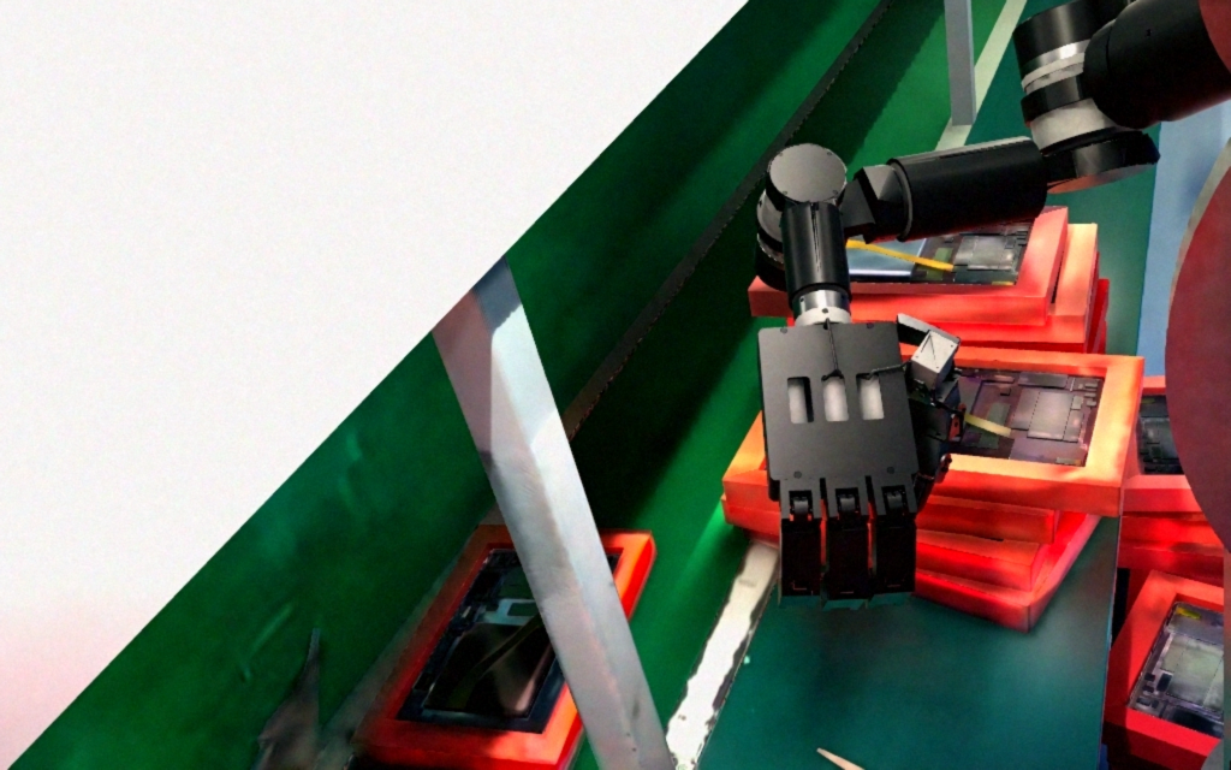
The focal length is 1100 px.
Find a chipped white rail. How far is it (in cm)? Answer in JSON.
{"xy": [709, 685], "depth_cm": 106.7}
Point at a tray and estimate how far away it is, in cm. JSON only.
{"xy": [1098, 487], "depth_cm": 98.4}
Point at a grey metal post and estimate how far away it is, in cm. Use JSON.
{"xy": [537, 446], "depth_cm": 73.3}
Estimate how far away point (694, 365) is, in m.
1.596
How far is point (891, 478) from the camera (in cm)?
78.6
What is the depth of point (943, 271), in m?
1.248
